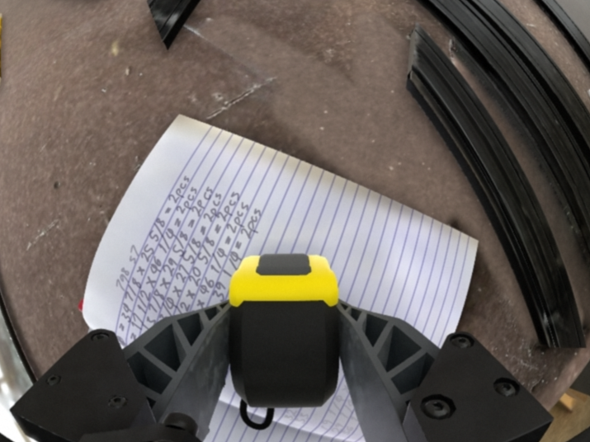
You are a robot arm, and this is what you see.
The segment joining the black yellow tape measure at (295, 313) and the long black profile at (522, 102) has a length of 24cm.
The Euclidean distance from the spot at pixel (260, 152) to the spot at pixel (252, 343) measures 11cm.
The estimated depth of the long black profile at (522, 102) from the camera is 18cm.
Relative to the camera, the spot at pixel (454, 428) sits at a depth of 3cm.
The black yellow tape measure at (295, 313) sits 9cm from the camera.
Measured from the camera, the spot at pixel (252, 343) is 9cm away.
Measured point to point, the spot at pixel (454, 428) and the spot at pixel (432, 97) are 19cm apart.
